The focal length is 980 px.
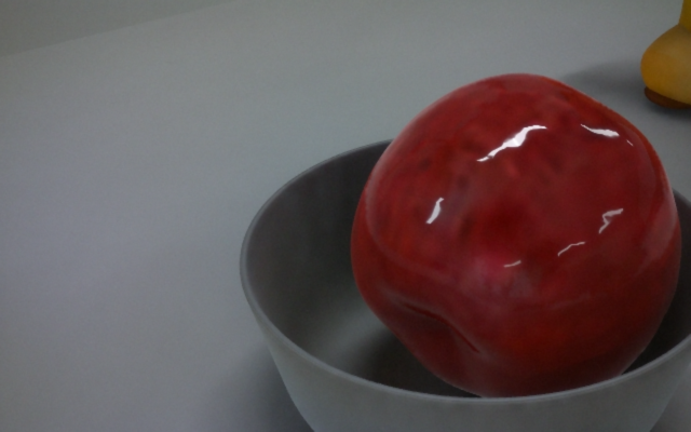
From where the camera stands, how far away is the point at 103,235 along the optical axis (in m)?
0.347

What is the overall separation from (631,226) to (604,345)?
2.8 centimetres

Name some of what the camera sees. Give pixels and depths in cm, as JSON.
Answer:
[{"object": "red apple", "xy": [515, 223], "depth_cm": 21.3}]

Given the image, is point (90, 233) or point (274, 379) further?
point (90, 233)

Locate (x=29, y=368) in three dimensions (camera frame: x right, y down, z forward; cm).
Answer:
(-9.3, 4.5, 28.6)

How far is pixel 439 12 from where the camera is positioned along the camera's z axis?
1.722 feet

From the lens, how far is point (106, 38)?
1.684 ft

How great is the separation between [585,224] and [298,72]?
269 millimetres

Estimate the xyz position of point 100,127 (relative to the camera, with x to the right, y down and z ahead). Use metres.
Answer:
(-0.106, -0.038, 0.422)

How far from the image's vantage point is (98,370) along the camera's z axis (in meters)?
0.284

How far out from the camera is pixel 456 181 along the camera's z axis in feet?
0.718

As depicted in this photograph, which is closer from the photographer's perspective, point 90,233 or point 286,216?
point 286,216

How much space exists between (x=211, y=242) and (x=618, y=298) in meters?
0.163

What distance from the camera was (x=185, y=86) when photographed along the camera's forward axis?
45.5 centimetres

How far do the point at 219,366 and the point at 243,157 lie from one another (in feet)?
0.423

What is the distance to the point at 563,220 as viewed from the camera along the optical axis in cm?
21.4

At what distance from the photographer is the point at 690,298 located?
0.247 m

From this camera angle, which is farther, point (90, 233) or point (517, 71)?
point (517, 71)
